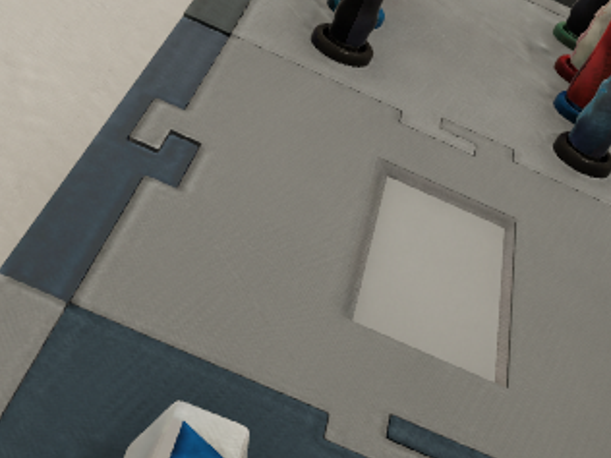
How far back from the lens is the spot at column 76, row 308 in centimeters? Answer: 17.3
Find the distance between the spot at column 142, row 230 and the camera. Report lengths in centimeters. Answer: 19.3
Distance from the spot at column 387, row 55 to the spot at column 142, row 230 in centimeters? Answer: 10.5
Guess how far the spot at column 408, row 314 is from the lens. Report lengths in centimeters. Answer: 20.6
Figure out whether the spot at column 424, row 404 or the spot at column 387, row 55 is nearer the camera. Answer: spot at column 424, row 404
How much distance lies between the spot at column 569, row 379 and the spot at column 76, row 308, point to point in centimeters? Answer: 8.0
